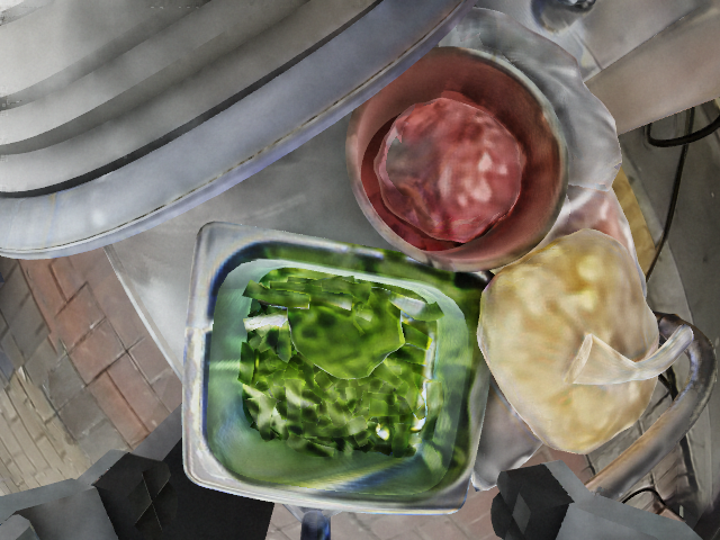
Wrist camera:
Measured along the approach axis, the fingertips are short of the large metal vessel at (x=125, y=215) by 0.9 cm.
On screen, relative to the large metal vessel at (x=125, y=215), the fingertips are lower.
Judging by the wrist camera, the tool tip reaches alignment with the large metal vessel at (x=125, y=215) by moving up.
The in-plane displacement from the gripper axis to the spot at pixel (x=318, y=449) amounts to 1.8 cm to the left and 7.1 cm down.
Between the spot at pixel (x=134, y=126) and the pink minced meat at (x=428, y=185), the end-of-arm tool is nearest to the spot at pixel (x=134, y=126).
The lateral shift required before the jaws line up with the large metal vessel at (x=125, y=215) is 4.9 cm to the left.
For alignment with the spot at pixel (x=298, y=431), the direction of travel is left.
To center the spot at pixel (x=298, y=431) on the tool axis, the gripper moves 3.1 cm to the left and 6.0 cm down.
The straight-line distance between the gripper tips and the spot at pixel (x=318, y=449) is 14.6 cm.
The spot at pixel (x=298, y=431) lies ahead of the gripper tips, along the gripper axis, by 12.9 cm.
